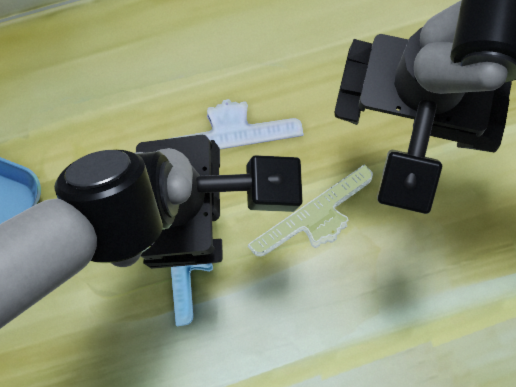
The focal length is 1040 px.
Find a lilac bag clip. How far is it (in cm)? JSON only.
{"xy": [225, 129], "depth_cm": 106.5}
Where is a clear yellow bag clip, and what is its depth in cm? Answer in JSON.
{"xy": [317, 220], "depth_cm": 103.5}
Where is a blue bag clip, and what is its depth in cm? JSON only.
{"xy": [183, 281], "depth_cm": 102.7}
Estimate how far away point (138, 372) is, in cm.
101.4
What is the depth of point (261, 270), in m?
1.036
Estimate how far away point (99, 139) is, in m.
1.077
